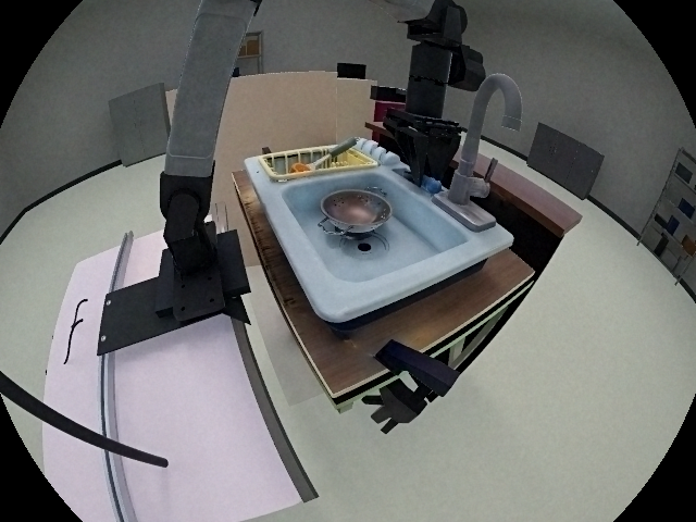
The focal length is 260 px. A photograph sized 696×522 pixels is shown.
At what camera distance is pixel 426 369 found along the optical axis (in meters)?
0.20

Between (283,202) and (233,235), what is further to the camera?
(233,235)

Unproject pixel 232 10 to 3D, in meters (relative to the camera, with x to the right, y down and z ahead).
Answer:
(-0.107, -0.231, 0.137)

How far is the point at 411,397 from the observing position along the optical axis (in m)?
0.26

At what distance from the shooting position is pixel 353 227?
0.32 meters

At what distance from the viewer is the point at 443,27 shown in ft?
0.69

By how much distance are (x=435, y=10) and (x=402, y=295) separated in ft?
1.12

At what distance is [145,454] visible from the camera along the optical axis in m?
0.14

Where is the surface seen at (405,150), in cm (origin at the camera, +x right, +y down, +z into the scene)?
(8.6, -16.5, 35.4)

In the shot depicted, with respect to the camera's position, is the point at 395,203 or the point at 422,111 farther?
the point at 395,203

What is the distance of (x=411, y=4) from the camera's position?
0.19 metres

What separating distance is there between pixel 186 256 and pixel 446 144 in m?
0.39

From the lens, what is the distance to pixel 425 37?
243 mm

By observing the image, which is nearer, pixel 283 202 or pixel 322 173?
pixel 283 202

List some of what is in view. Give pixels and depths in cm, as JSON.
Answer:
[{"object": "metal colander", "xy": [352, 215], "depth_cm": 38.0}, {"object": "yellow dish rack", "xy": [360, 161], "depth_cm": 41.5}, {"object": "spatula", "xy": [352, 140], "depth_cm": 44.9}, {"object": "toy sink", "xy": [422, 255], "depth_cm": 33.7}]

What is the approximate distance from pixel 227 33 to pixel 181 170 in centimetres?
15.0

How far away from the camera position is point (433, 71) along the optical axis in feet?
0.85

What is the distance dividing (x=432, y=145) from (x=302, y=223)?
0.764 feet
